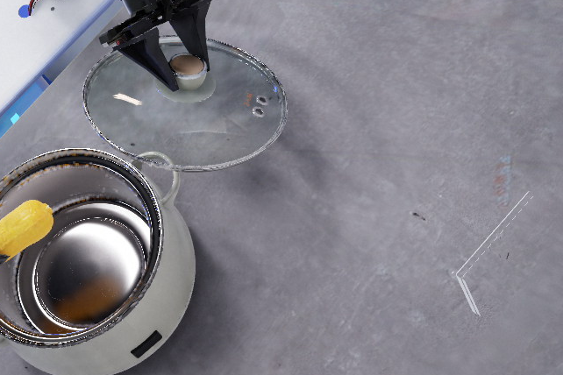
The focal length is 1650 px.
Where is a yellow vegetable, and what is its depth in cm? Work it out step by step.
Position in the image: (16, 228)
Edge pixels: (0, 219), (22, 250)
Size in pixels = √((22 − 0)² + (250 − 219)²) = 38 px
Real size ≈ 4.1 cm
Depth = focal length × real size ÷ size in pixels = 1650 × 4.1 ÷ 38 = 178.0 cm
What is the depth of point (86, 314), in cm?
187.8
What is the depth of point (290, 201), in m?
1.92
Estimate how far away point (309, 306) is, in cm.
185.8
